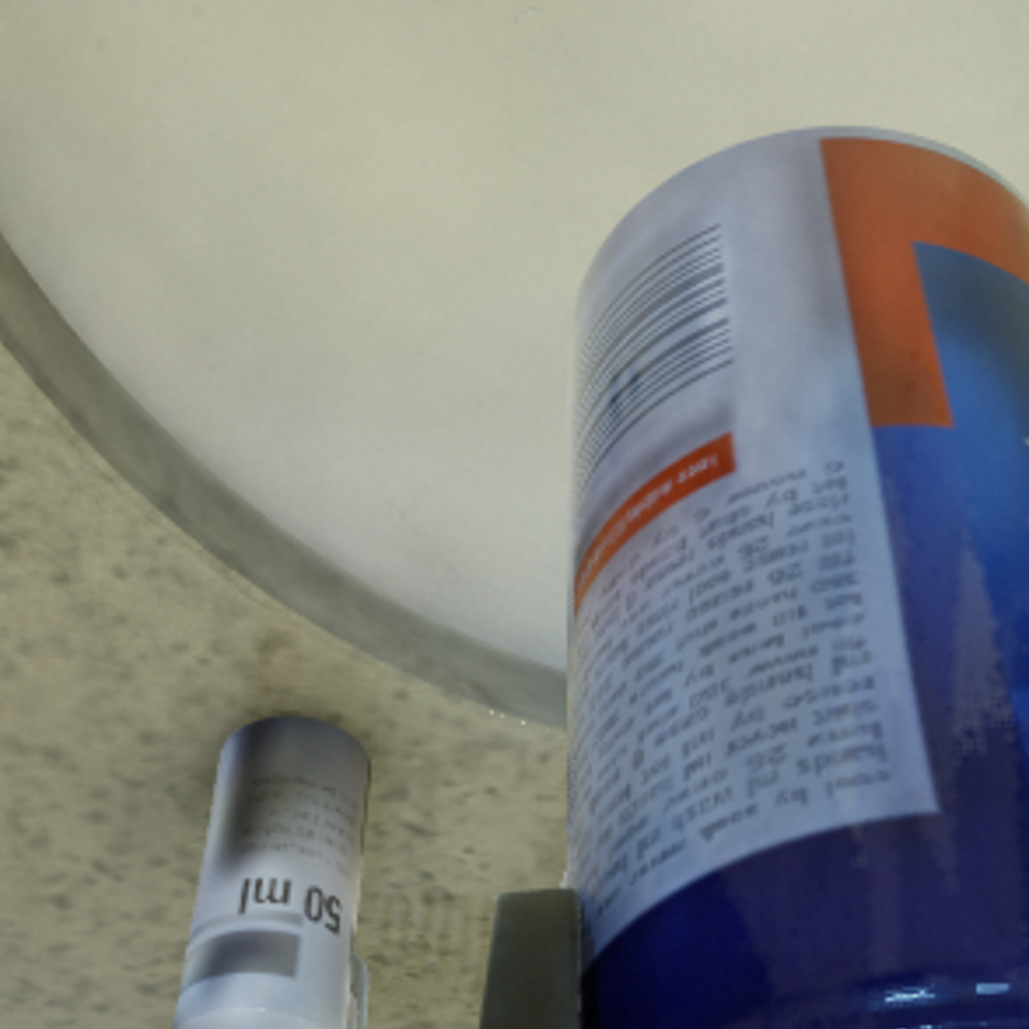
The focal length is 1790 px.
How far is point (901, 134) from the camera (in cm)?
20.7
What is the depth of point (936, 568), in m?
0.155
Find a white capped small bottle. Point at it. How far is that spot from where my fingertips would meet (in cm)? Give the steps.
Where the fingertips would meet: pixel (905, 961), depth ≈ 16.7 cm
White capped small bottle: pixel (292, 992), depth ≈ 36.6 cm
Ahead = object depth - fingertip depth = 36.6 - 16.7 = 19.9 cm
Right of the fingertips ≈ -9.2 cm
Down from the fingertips ≈ 5.6 cm
Straight-line distance = √(ahead² + right² + down²) = √(19.9² + (-9.2)² + 5.6²) = 22.6 cm
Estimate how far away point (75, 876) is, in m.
0.460
